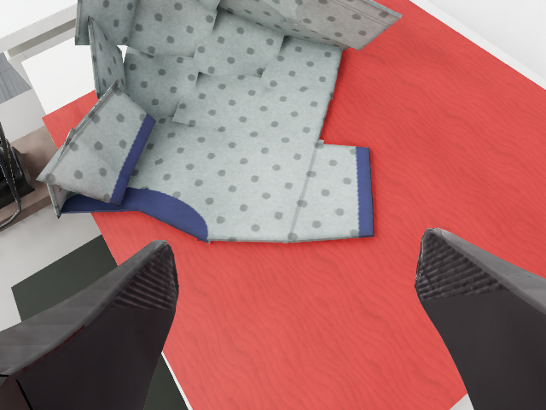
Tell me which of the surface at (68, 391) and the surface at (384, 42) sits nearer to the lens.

The surface at (68, 391)

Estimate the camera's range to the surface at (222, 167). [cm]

40.0 cm

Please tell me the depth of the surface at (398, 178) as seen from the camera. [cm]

38.1 cm

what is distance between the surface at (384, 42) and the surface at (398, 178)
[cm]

19.6 cm

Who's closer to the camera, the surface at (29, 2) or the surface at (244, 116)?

The surface at (244, 116)

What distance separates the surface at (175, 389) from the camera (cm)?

41.4 cm

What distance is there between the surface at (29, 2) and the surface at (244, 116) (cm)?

57.3 cm

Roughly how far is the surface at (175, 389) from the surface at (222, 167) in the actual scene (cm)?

24.6 cm

